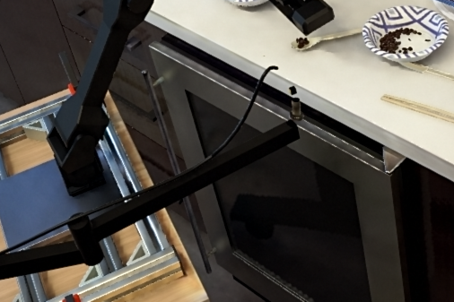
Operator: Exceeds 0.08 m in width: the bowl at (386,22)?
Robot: Yes
